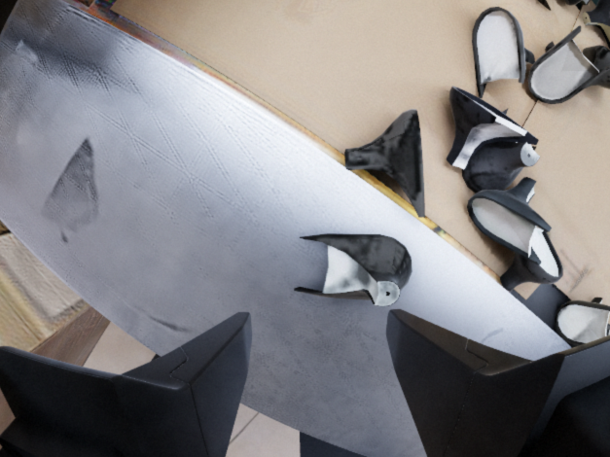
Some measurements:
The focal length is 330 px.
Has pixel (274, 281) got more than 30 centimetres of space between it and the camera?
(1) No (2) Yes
1
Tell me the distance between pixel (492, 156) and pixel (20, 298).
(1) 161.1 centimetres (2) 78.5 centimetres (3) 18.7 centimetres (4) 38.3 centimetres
4
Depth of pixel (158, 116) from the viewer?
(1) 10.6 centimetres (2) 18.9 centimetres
2
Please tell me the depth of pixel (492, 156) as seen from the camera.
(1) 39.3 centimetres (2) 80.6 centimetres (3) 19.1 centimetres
3
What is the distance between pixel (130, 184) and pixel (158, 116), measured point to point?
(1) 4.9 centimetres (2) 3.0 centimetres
1
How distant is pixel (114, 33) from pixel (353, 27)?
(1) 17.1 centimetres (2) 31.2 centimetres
1
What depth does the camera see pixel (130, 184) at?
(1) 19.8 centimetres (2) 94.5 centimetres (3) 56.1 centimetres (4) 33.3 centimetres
1
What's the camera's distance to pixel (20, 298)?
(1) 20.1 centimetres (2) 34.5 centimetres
1
